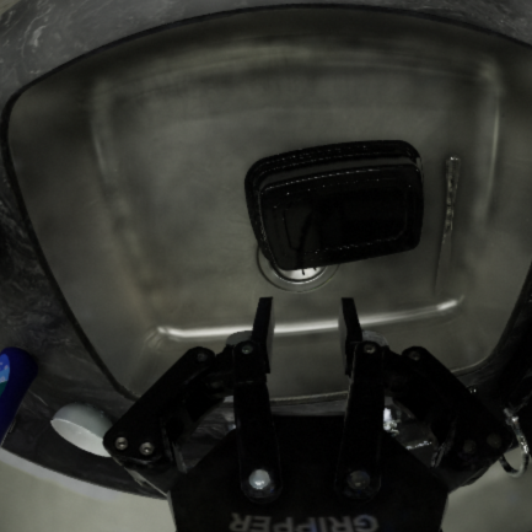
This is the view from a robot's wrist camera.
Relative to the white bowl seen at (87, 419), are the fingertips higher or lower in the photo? Higher
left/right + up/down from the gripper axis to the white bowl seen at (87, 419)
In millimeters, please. 308 millimeters left, then 236 millimeters down
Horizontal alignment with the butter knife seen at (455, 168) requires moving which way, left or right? Right
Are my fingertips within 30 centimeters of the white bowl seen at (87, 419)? No
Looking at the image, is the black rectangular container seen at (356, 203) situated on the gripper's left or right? Right
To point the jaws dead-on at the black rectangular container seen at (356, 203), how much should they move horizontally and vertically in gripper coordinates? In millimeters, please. 57 millimeters right, then 15 millimeters up
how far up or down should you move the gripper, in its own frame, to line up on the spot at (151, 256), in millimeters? 63 millimeters down
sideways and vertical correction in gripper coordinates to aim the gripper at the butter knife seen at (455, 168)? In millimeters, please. 196 millimeters right, then 57 millimeters up
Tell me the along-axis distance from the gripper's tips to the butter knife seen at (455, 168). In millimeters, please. 219 millimeters
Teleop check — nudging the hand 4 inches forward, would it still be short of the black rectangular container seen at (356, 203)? Yes
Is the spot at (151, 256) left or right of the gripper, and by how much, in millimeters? 214 millimeters left
